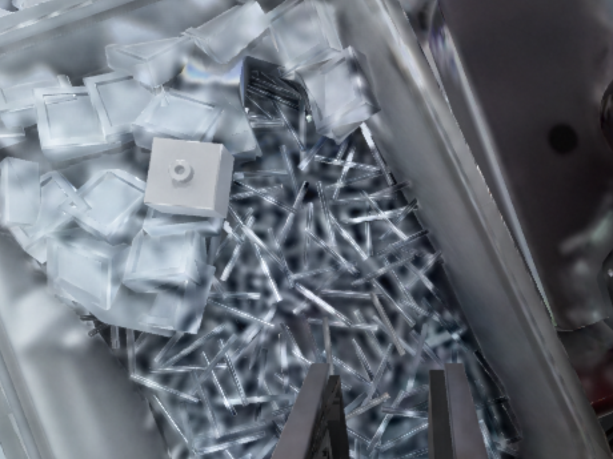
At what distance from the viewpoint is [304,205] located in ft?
0.59

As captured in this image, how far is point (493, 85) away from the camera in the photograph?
16.2 centimetres

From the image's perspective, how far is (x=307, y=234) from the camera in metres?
0.17

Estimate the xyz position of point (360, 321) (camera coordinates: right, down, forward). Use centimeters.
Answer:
(1.9, 3.0, 17.0)

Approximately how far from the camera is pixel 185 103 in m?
0.18

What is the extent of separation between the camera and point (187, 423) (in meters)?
0.17

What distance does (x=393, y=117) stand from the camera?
0.557 ft

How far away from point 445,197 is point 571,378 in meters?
0.06

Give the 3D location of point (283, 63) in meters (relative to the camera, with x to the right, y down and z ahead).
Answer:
(-0.005, -0.052, 0.175)

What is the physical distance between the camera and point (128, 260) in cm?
16.6

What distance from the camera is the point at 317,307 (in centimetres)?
17.4

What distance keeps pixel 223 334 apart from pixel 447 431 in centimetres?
10.3

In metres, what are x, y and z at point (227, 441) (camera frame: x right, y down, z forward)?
(-0.022, 0.065, 0.169)

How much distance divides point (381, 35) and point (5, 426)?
5.64 inches

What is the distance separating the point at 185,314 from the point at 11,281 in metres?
0.05

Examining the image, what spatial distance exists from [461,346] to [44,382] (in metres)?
0.12

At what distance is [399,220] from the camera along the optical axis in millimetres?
172
